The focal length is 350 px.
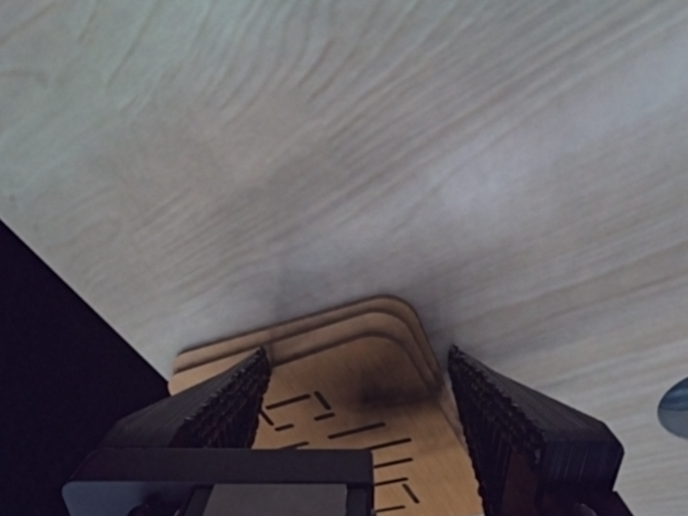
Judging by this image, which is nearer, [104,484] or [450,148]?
[104,484]

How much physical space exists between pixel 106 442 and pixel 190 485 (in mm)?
27

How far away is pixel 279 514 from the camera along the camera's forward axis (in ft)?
0.25

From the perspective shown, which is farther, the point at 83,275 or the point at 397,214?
the point at 83,275

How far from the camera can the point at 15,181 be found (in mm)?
160

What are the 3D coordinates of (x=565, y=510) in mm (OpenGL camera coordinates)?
(54, -61, -86)

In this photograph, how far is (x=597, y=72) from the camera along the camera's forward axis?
104 mm

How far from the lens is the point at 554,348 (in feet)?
0.52

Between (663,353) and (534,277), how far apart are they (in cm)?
7.1

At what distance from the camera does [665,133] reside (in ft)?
0.36

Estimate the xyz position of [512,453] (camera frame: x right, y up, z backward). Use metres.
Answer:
(0.052, -0.059, -0.107)

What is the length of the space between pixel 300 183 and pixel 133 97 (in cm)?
7.1

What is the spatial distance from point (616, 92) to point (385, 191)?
8.3 centimetres

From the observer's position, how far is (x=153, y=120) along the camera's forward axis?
136 mm

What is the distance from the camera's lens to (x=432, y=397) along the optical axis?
166 mm

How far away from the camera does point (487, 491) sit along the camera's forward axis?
124 mm

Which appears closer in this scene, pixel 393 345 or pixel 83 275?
pixel 393 345
